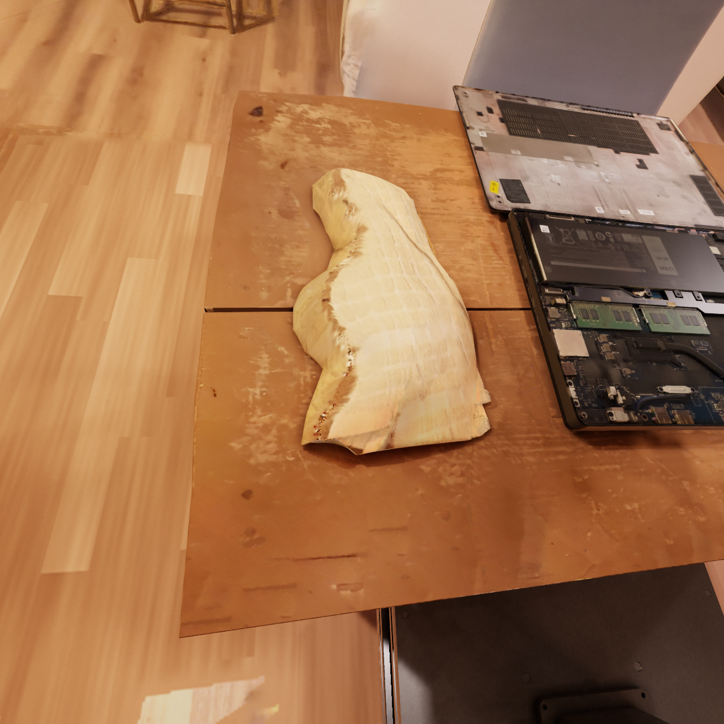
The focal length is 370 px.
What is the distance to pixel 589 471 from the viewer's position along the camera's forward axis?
314mm

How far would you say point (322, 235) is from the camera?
377 millimetres

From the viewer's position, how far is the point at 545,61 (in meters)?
0.66

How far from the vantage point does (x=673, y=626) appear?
1.975ft

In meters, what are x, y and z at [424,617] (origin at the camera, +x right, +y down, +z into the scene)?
(0.092, 0.379, 0.549)

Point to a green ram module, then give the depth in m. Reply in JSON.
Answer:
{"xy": [657, 320], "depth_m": 0.375}

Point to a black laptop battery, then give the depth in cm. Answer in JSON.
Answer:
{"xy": [692, 266], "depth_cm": 41.7}

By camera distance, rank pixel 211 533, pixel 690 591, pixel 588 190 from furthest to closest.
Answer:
pixel 690 591
pixel 588 190
pixel 211 533

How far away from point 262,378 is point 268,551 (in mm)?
127

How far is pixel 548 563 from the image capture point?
277 mm

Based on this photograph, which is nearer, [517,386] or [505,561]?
[505,561]

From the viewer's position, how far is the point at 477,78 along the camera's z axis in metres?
0.66

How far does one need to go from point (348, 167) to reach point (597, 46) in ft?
1.90

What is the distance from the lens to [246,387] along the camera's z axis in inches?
11.65

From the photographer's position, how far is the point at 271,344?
315 millimetres

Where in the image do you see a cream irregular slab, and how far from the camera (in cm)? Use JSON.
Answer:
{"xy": [422, 366], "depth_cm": 29.1}

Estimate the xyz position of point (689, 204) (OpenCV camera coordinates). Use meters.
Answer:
(0.445, -0.214, 0.504)

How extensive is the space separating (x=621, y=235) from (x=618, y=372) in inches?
7.07

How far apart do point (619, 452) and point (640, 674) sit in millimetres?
501

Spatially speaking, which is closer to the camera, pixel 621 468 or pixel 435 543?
pixel 435 543
